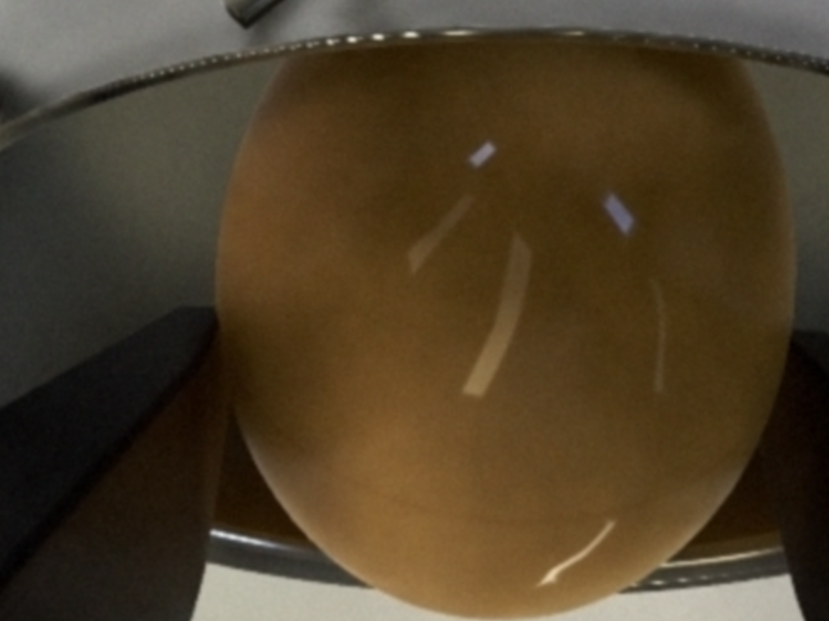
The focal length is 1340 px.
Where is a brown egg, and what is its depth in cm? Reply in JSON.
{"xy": [530, 364], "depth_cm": 8.5}
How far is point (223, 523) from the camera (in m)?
0.136
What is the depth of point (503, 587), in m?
0.098
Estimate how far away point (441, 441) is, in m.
0.088
